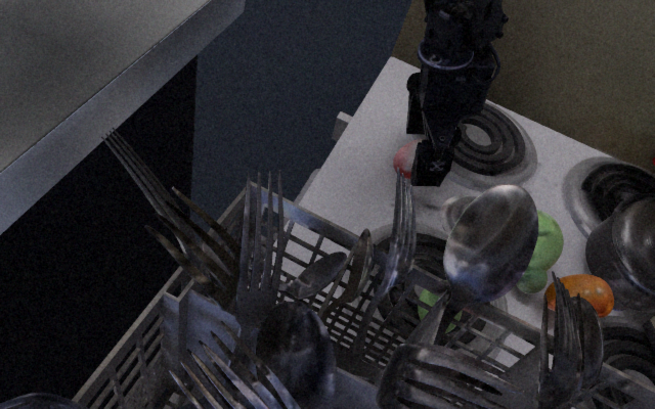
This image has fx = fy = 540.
(1) How far does the metal utensil @ (259, 363) lie from the point of view of this shot?
(a) 204 mm
(b) 419 mm
(c) 861 mm
(d) 99 mm
Solution: a
(2) Please tell me the depth of the spot at (479, 366) as seen from the camera.
(a) 46 mm
(b) 23 mm
(c) 91 mm
(d) 183 mm
Solution: d
(3) For the spot at (620, 217) and the large silver spoon @ (504, 246), whose distance to the camera is larger?
(a) the large silver spoon @ (504, 246)
(b) the spot at (620, 217)
Solution: b
(4) Estimate how far from the lens the spot at (253, 189) is.
(a) 283 mm
(b) 591 mm
Solution: a
(5) Let me know the depth of the silver cutlery @ (384, 397).
(a) 321 mm
(b) 206 mm
Solution: b
